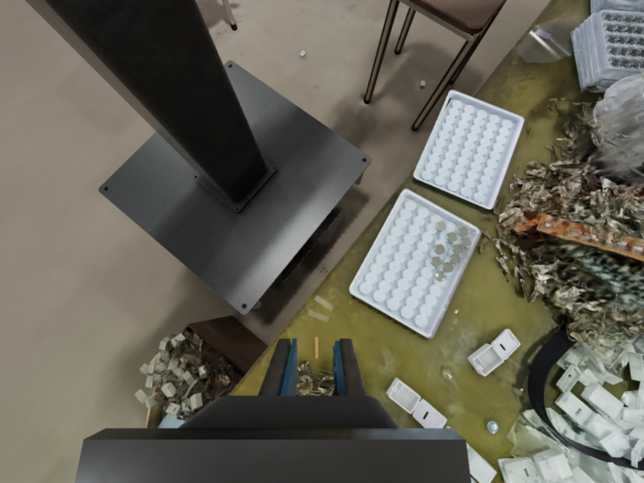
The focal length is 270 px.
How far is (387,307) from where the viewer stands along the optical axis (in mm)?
274

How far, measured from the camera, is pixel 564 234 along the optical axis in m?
0.25

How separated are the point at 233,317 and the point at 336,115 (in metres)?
0.91

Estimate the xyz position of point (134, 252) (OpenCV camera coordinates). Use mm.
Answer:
(-710, 42, 1016)

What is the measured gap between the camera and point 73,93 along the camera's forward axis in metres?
1.16

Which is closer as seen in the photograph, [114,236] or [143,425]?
[143,425]

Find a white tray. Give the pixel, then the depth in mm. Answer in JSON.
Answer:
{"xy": [483, 141], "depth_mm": 321}

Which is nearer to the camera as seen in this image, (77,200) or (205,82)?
(205,82)

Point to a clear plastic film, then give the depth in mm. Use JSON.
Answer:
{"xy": [556, 47], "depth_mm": 346}

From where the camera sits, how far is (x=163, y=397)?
1.928 ft

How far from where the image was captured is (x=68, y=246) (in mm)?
1021

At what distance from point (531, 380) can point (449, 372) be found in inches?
2.95

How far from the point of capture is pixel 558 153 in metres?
0.32

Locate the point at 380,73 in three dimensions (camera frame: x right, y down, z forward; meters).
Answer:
(0.257, -0.734, 1.175)

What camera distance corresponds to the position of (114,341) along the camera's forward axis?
95.0 cm

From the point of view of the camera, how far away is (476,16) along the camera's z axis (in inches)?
27.24

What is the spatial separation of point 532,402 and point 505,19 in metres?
1.66

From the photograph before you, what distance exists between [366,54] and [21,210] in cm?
155.9

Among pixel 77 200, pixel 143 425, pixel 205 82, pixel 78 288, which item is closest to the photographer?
pixel 205 82

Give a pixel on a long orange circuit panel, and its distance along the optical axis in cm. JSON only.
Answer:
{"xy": [578, 223], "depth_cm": 25.1}

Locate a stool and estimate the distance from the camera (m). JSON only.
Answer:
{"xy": [466, 19], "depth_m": 0.690}
